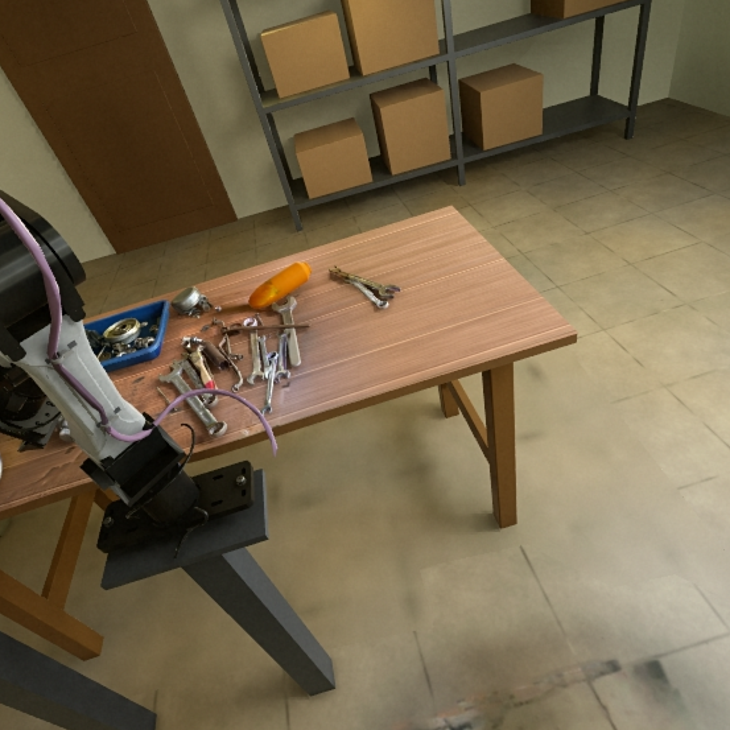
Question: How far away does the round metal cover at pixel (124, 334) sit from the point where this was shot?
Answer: About 97.9 centimetres.

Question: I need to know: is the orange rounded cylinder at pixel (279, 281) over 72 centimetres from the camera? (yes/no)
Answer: Yes.

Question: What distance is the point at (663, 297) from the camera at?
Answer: About 169.9 centimetres.

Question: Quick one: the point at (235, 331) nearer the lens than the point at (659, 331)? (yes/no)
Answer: Yes.

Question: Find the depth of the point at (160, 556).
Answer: About 58.9 centimetres.

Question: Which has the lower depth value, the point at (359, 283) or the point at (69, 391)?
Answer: The point at (69, 391).

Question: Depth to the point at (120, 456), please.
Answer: About 50.5 centimetres.

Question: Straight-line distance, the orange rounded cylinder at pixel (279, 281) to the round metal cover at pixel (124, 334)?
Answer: About 34.1 centimetres.

